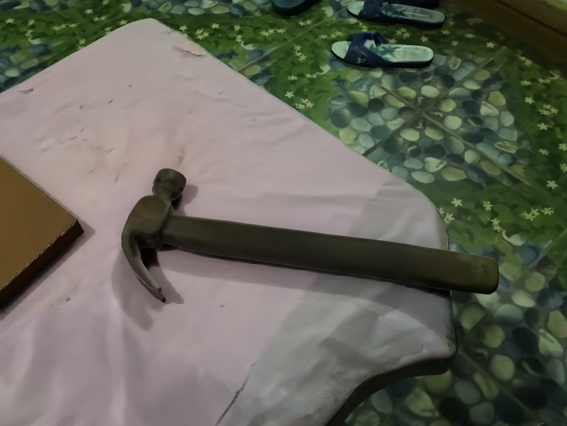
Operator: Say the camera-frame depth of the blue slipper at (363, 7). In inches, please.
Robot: Around 54.6 inches
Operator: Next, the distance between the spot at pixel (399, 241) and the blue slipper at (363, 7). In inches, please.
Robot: Around 43.4 inches
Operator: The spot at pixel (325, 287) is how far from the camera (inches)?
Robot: Around 16.9 inches
